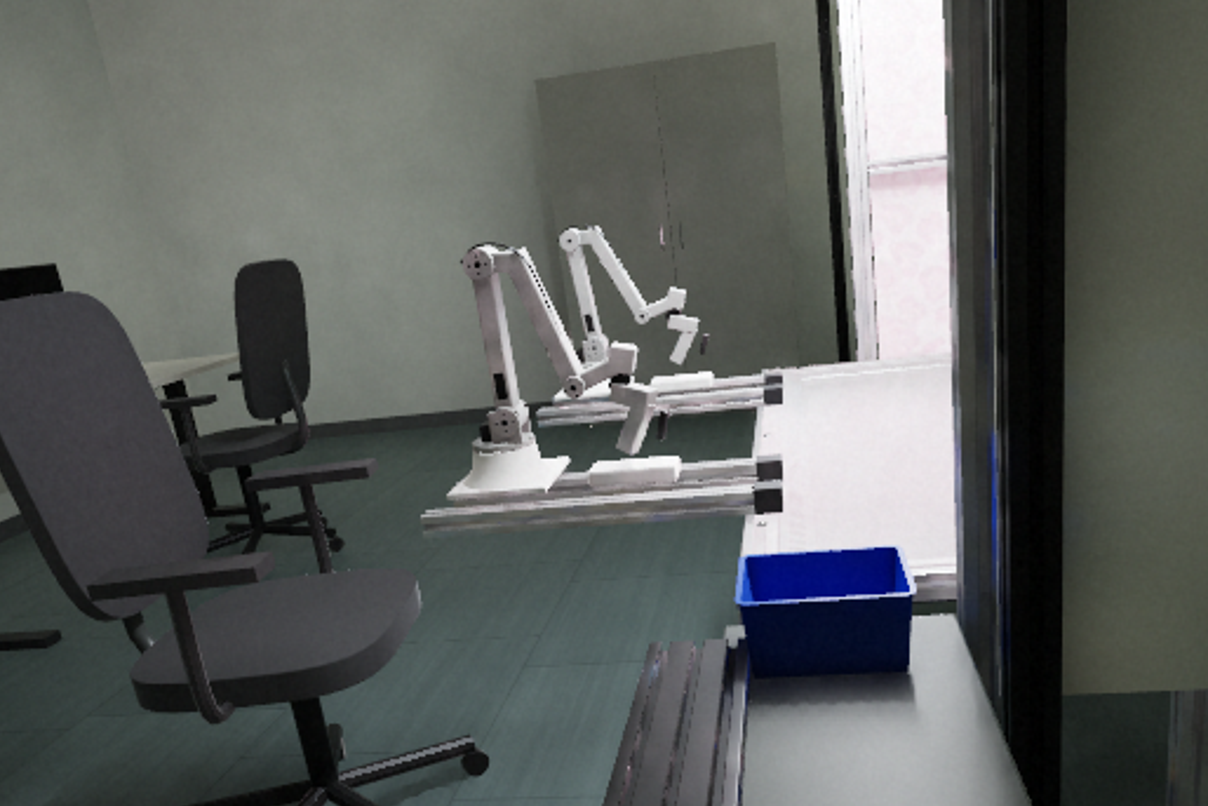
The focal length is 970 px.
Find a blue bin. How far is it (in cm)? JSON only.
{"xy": [851, 628], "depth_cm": 78.7}
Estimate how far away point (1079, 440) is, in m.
0.758
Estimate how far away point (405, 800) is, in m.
2.051
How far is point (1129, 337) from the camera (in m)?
0.729
